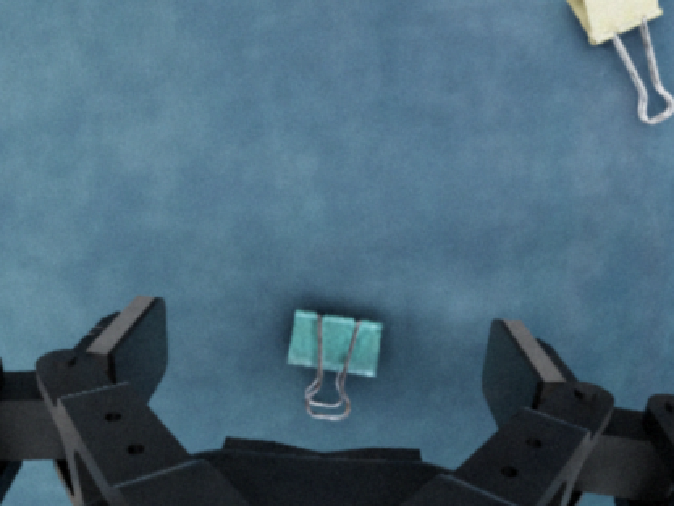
Which is closer to the gripper's jaws: the yellow binder clip @ (629, 2), or the teal binder clip @ (348, 346)? Answer: teal binder clip
What left-right and up-down translation of the end effector aligns it with the spot at (663, 136), leaving depth alone? Answer in inches. Answer: right 5.0 and up 2.1
Q: how far are the fingertips from the spot at (550, 261)? Answer in inches. Digits only. Answer: 3.9
What's the distance to the spot at (663, 136) from the camera position? Answer in inches. Digits only. Answer: 7.4
